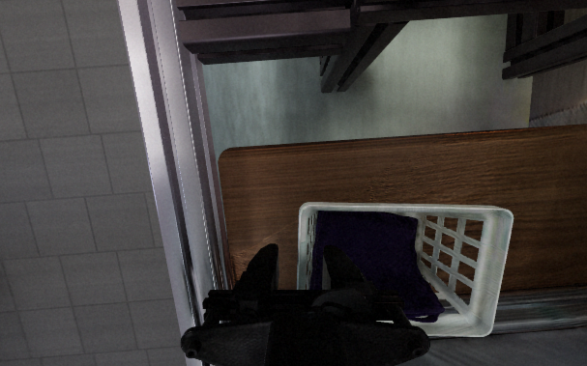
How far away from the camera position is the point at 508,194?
0.669 ft

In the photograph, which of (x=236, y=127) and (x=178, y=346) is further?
(x=178, y=346)

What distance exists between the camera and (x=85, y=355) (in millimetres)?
1250

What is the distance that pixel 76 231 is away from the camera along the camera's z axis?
1.128m

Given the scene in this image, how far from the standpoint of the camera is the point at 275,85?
31.1 centimetres

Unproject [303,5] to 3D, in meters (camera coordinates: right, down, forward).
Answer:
(0.007, -0.133, 0.154)

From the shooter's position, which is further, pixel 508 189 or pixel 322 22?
pixel 508 189

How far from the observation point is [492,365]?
0.160 m

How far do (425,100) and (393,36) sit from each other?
0.201 metres

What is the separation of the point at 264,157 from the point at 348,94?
0.193 meters

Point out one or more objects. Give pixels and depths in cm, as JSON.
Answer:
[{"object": "white basket", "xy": [490, 267], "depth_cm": 15.4}]

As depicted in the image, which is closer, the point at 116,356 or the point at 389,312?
the point at 389,312

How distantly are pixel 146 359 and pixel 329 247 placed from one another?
1.727 meters

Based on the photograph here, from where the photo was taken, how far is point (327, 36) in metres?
0.151

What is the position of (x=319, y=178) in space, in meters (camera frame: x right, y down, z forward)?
(0.026, -0.005, 0.202)

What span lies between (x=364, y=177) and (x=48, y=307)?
73.62 inches

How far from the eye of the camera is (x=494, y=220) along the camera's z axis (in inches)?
5.92

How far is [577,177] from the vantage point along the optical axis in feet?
0.658
